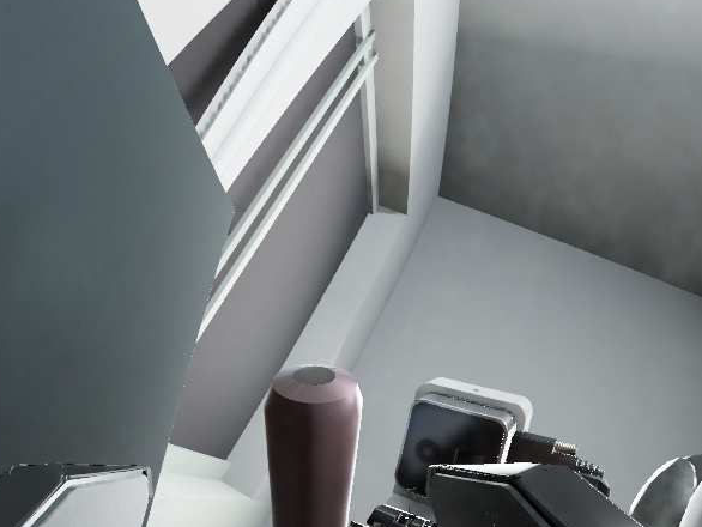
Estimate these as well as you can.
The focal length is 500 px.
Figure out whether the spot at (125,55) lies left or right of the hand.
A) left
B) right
A)
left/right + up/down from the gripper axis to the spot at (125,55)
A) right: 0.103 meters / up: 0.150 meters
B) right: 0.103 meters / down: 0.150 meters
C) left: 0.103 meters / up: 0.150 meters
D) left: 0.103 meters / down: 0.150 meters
C)
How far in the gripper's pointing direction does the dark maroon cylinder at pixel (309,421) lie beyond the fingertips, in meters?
0.010 meters
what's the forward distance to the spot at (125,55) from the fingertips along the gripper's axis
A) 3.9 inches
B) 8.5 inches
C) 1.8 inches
B)
